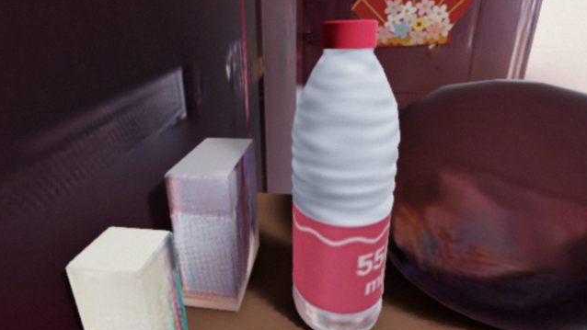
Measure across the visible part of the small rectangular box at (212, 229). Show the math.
Actual size ≈ 12.9 cm
Edge pixels: (208, 138), (216, 308)
Apparent size = sqrt((216 - 208)^2 + (308 - 138)^2) = 170 px
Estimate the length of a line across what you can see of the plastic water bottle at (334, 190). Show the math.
Actual size ≈ 6.1 cm
Edge pixels: (291, 190), (393, 190)
Apparent size = 393 - 291 = 102 px
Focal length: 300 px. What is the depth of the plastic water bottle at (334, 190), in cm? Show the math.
Depth = focal length * actual size / apparent size = 300 * 6.1 / 102 = 17.9 cm
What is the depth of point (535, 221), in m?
0.157
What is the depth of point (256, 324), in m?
0.214
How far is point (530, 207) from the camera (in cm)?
15.9
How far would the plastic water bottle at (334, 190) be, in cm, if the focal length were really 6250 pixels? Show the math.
Depth = focal length * actual size / apparent size = 6250 * 6.1 / 102 = 373.8 cm
